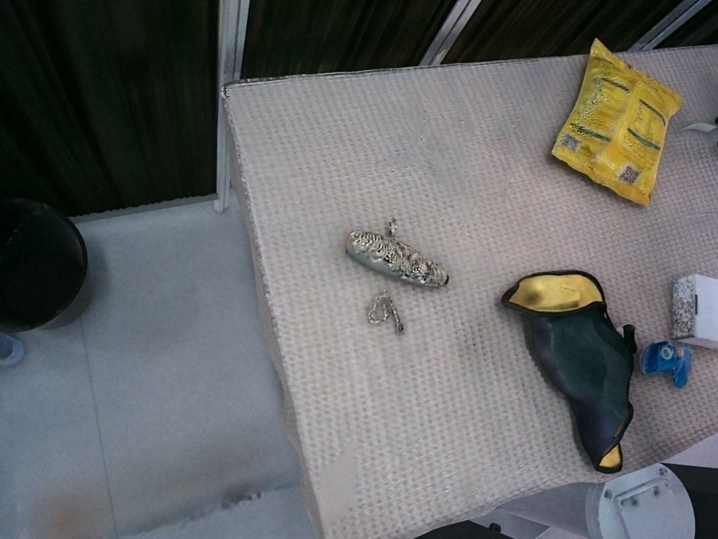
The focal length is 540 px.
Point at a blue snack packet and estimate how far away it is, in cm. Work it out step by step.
Pixel: (661, 352)
Endpoints: (643, 350), (691, 370)
Size in pixels = √((691 - 643)² + (370 - 350)²) = 52 px
Actual size ≈ 7.5 cm
Depth = focal length × actual size / size in pixels = 540 × 7.5 / 52 = 77.9 cm
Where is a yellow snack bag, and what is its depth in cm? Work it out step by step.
Pixel: (613, 90)
Endpoints: (575, 105), (663, 138)
Size in pixels = √((663 - 575)² + (138 - 105)²) = 94 px
Actual size ≈ 14.2 cm
Depth = focal length × actual size / size in pixels = 540 × 14.2 / 94 = 81.6 cm
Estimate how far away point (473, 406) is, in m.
0.676
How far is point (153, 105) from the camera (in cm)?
88.5
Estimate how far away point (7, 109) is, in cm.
79.9
